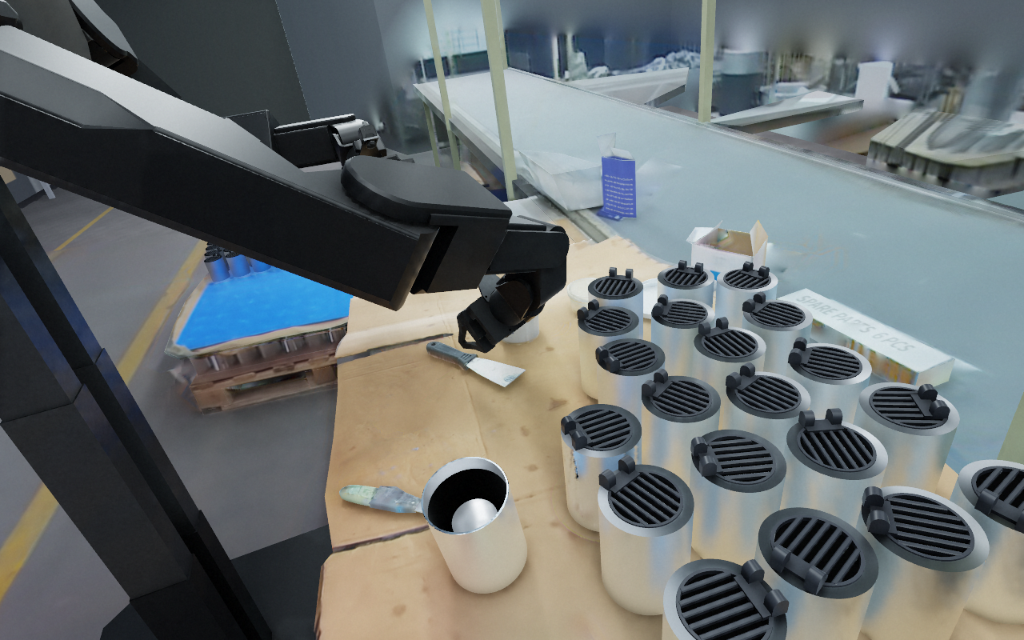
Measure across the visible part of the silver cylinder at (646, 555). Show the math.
Actual size ≈ 13.5 cm
Opposite edges: (646, 465), (646, 615)
Size in the image = 615 - 465 = 150 px
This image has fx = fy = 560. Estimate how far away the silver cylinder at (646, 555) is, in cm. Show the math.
Distance = focal length × actual size / size in the image = 560 × 13.5 / 150 = 50.4 cm
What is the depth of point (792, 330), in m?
0.70
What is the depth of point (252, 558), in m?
1.27
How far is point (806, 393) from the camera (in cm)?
59.9
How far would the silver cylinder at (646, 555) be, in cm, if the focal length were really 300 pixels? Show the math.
Distance = focal length × actual size / size in the image = 300 × 13.5 / 150 = 27.0 cm
